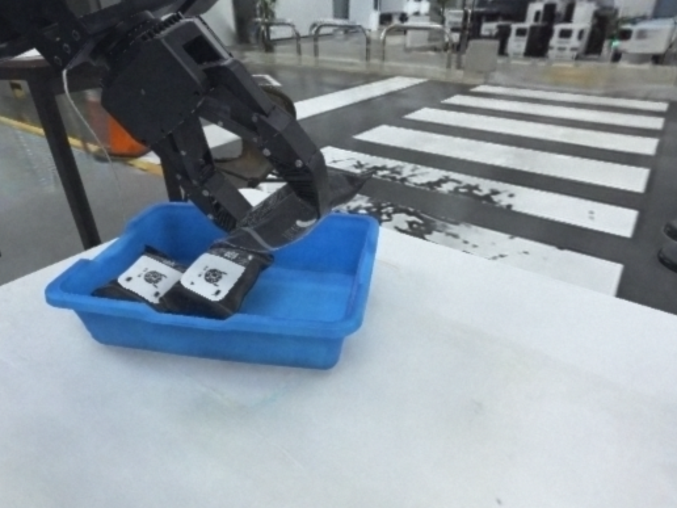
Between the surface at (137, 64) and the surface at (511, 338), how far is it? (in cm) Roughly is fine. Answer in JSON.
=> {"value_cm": 44}
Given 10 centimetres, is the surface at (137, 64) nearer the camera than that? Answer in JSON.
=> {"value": false}
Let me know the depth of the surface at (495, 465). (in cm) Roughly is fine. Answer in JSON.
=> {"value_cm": 35}
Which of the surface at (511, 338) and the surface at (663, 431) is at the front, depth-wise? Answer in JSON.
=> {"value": "surface at (663, 431)"}
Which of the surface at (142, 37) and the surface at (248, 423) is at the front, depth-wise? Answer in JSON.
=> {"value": "surface at (142, 37)"}
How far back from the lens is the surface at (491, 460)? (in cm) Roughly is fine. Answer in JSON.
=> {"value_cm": 35}
